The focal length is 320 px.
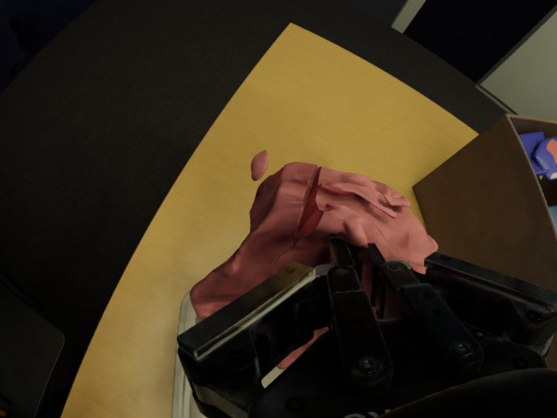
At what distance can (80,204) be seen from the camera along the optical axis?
113.2 centimetres

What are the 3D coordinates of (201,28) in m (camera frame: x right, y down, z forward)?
(-0.452, -1.027, 1.603)

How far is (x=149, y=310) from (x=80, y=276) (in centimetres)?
84.7

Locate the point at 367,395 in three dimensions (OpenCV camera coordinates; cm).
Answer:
(2.0, 4.3, 6.4)

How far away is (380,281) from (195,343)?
0.079 m

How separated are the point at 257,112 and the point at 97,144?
100.1 centimetres

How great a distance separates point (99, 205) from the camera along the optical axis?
1.152m

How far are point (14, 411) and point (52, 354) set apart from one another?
0.132 meters

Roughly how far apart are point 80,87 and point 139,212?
0.757m

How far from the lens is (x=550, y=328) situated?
0.072 metres

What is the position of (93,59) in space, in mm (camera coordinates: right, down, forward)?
(-987, -776, 1371)

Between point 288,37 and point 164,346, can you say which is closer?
point 164,346

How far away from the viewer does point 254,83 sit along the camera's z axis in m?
0.607

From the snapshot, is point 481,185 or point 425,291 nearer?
point 425,291

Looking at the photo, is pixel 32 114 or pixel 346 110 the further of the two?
pixel 32 114

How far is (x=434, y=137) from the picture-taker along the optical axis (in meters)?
0.683

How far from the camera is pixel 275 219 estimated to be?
170 millimetres

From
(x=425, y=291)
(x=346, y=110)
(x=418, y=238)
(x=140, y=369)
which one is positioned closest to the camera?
(x=425, y=291)

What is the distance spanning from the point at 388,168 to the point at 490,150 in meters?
0.228

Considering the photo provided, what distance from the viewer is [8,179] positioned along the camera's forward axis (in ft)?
3.508

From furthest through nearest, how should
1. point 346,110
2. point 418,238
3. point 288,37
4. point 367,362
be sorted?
point 288,37
point 346,110
point 418,238
point 367,362

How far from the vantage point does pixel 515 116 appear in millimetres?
376

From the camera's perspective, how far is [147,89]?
4.537 feet
